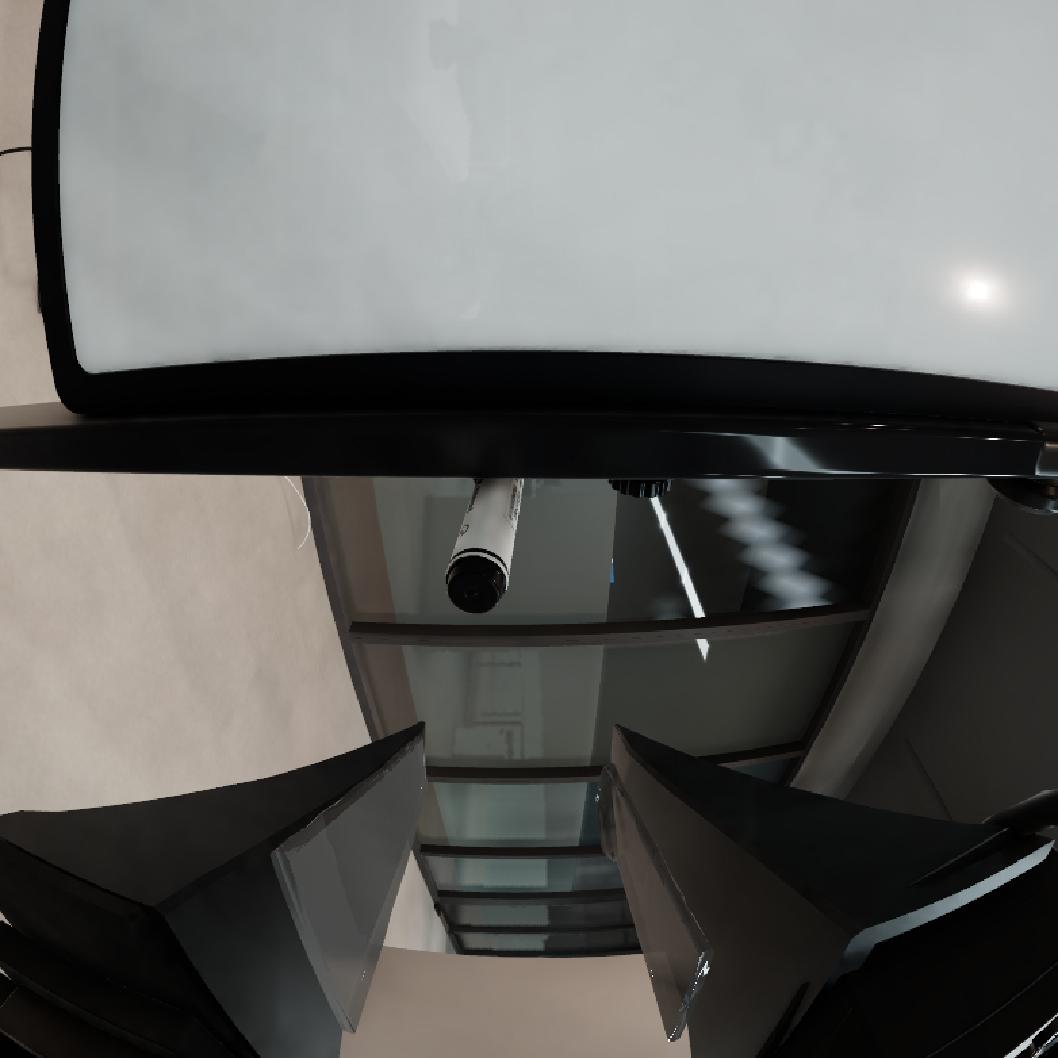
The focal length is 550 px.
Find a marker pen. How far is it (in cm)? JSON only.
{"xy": [471, 575], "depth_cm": 12.7}
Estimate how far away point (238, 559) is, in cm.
145.7
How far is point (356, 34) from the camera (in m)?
0.13
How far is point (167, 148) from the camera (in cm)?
13.8
